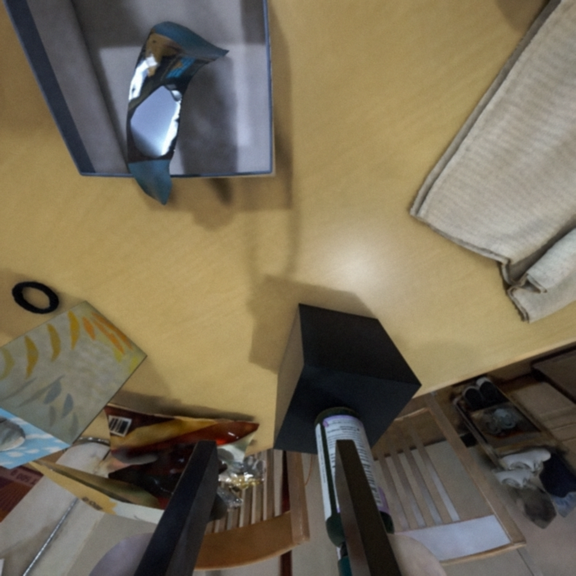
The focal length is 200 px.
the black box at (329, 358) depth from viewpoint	19.7 cm
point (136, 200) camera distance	22.1 cm
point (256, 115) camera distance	18.6 cm
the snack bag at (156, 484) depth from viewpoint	32.8 cm
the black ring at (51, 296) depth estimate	26.9 cm
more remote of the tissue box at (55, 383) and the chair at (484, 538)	the chair
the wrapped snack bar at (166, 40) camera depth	14.6 cm
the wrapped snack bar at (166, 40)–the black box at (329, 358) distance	28.6 cm
